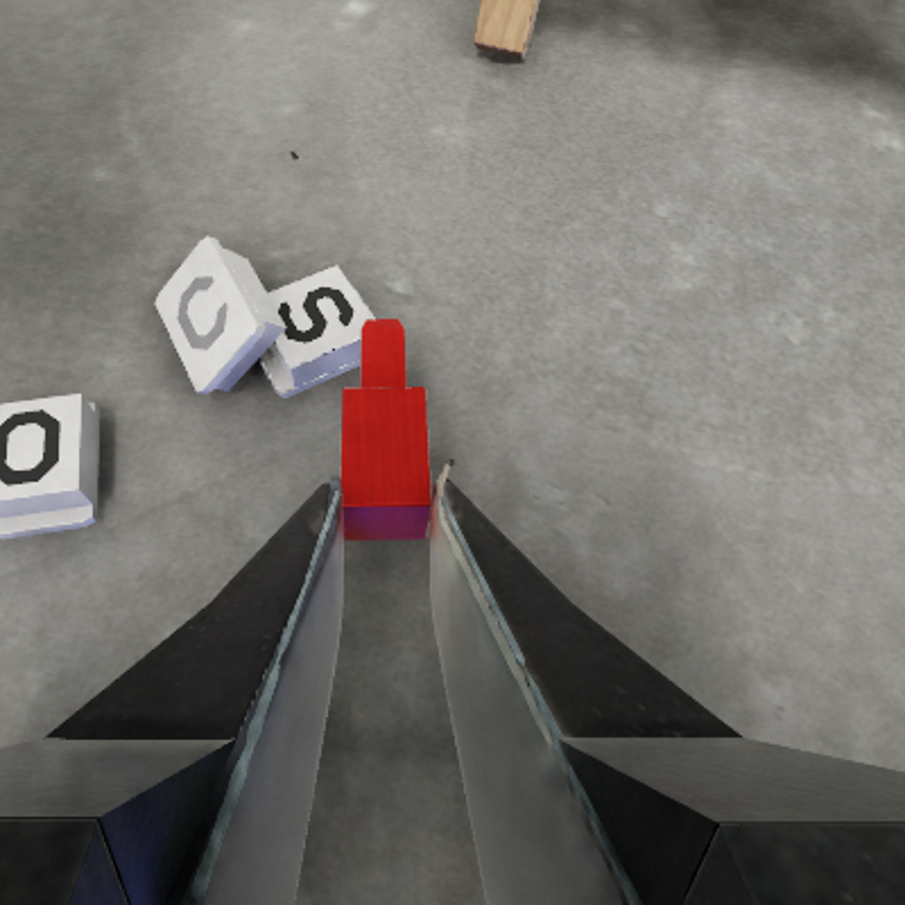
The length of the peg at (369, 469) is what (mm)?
I'd guess 40 mm.
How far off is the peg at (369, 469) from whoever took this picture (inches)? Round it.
About 4 in.
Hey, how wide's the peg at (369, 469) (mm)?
Probably around 14 mm.
